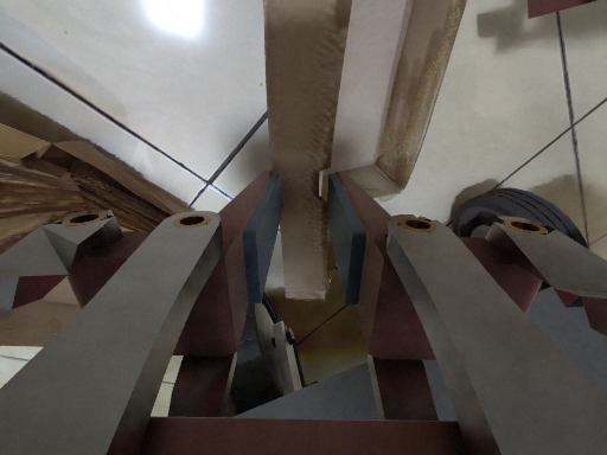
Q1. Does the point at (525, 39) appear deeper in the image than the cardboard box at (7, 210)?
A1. yep

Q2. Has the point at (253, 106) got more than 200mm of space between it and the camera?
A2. yep

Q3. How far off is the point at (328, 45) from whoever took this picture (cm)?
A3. That's 7.2cm.

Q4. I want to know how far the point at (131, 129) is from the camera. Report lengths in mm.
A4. Close to 250mm.

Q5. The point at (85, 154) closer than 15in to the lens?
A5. yep

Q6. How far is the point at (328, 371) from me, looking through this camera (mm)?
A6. Maybe 648mm.

